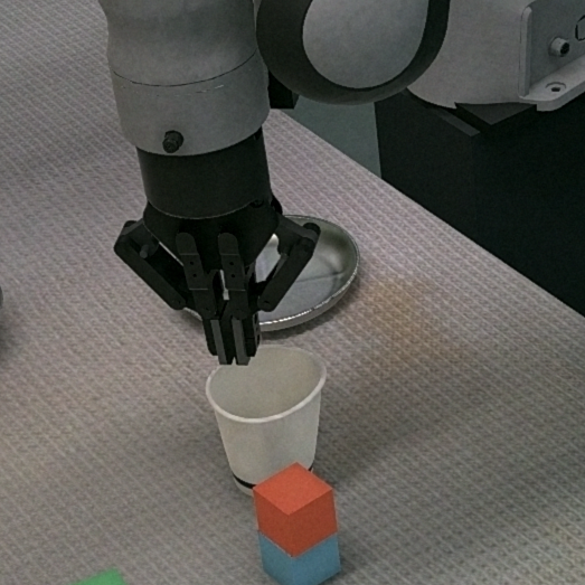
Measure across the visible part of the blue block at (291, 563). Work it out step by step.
Real size ~ 4.8 cm
Endpoints: (263, 563), (339, 565)
Size in pixels = sqrt((339 - 263)**2 + (565 - 563)**2) = 76 px
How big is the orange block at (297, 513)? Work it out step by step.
Real size ~ 5.0 cm
Endpoints: (274, 474), (316, 544)
Size in pixels = sqrt((316 - 274)**2 + (544 - 474)**2) = 82 px
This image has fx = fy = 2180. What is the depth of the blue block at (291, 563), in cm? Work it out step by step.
Depth = focal length * real size / size in pixels = 2180 * 4.8 / 76 = 137.7 cm
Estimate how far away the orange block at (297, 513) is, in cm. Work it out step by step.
Depth = focal length * real size / size in pixels = 2180 * 5.0 / 82 = 132.9 cm
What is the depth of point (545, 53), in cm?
177.1
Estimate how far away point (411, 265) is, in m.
1.614
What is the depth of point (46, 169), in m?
1.773
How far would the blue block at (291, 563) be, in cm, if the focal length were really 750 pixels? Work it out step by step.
Depth = focal length * real size / size in pixels = 750 * 4.8 / 76 = 47.4 cm
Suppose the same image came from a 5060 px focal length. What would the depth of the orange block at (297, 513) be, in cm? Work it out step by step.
Depth = focal length * real size / size in pixels = 5060 * 5.0 / 82 = 308.5 cm
